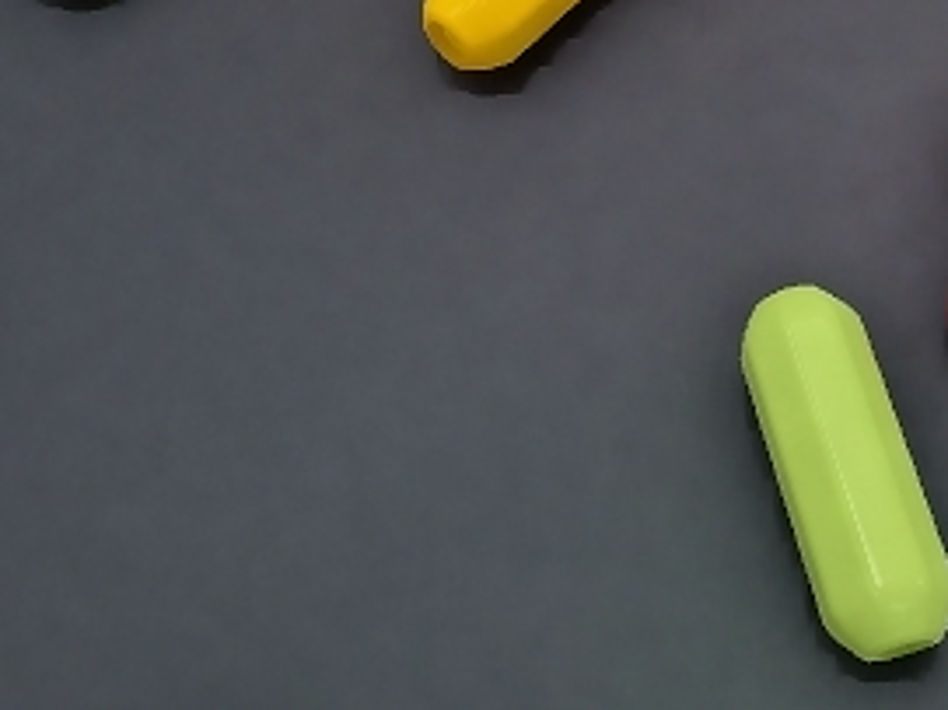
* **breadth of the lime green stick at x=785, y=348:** 1.8 centimeters.
